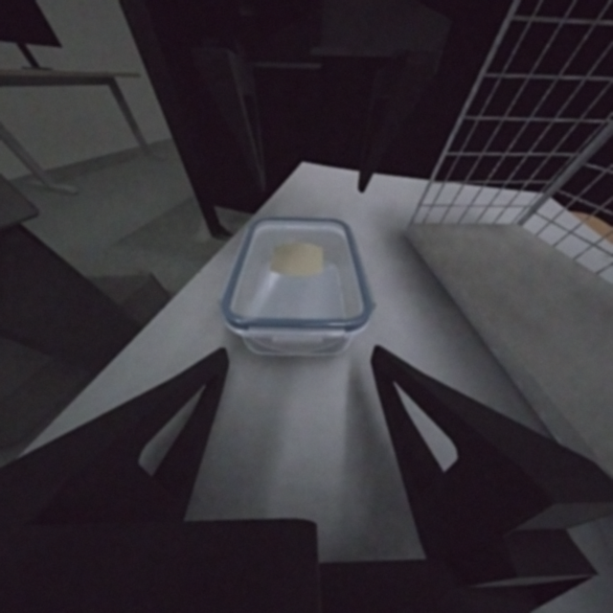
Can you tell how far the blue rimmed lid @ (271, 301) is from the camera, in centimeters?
10.7

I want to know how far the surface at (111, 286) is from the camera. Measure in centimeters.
50.2

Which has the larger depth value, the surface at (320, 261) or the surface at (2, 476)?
surface at (320, 261)

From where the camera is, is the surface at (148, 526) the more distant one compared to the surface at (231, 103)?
No.

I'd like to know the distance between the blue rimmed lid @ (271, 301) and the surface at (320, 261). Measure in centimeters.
4.7

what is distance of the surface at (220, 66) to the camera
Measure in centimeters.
10.0

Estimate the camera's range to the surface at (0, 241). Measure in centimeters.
23.7

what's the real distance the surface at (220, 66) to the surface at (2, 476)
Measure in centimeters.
17.8

